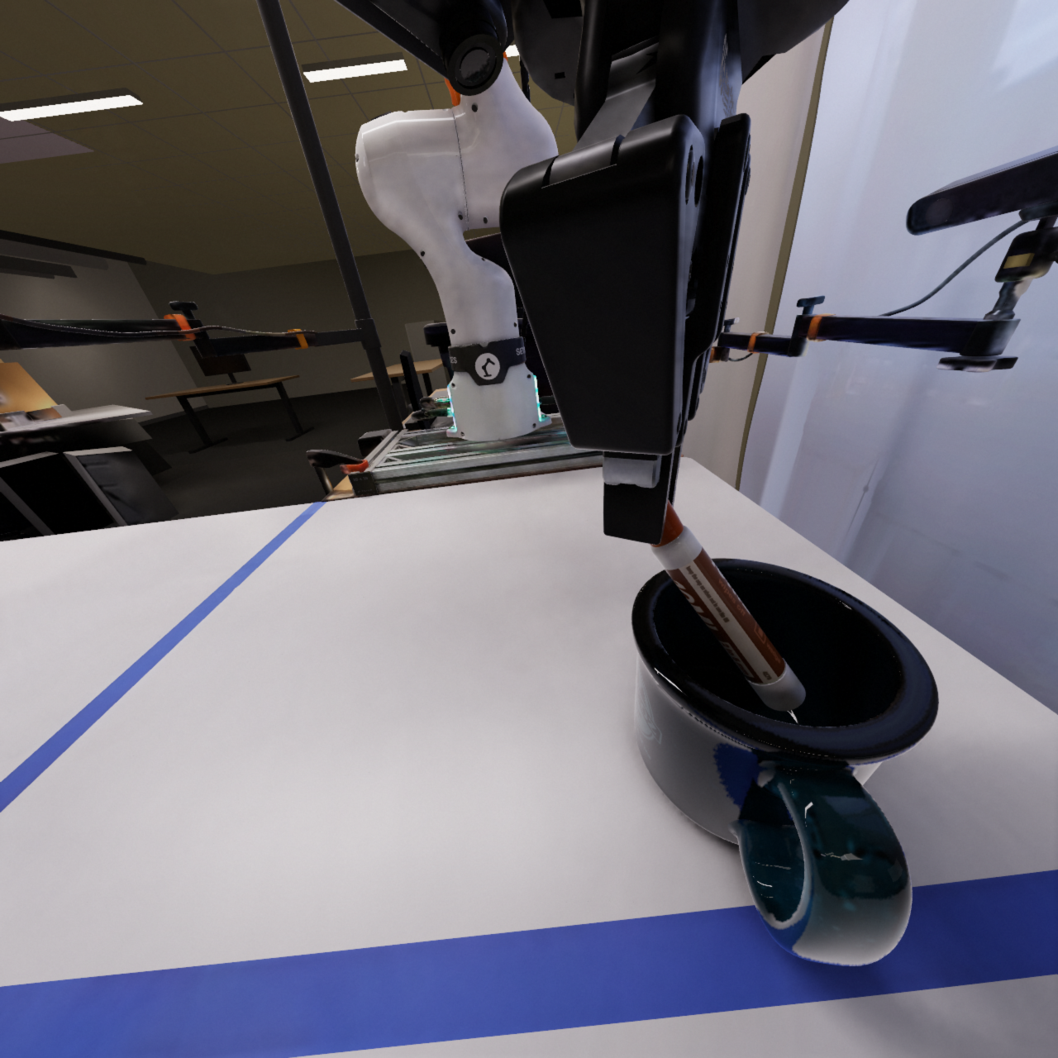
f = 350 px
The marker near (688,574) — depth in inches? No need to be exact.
5 inches
